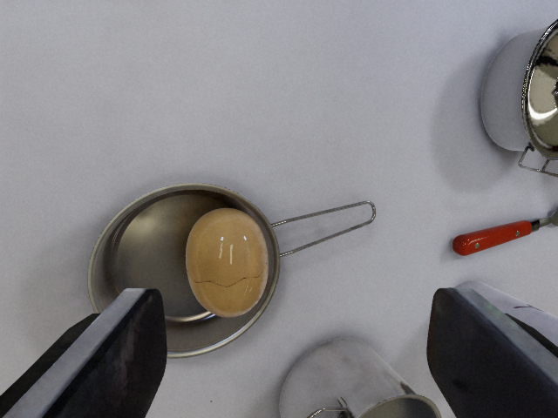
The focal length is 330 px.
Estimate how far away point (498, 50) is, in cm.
25.5
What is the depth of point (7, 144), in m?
0.157
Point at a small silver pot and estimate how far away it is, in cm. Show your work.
Position in the image: (510, 60)
Endpoints: (519, 34), (519, 168)
Apparent size = 168 - 34 = 134 px
True size ≈ 9.7 cm
Depth = focal length * true size / apparent size = 330 * 9.7 / 134 = 23.9 cm
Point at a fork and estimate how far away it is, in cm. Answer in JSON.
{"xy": [492, 239], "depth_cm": 28.2}
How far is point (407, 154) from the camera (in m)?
0.245
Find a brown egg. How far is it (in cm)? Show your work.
Position in the image: (244, 301)
Endpoints: (194, 295), (265, 288)
Apparent size = sqrt((265 - 194)^2 + (295 - 288)^2) = 71 px
True size ≈ 3.7 cm
Depth = focal length * true size / apparent size = 330 * 3.7 / 71 = 17.2 cm
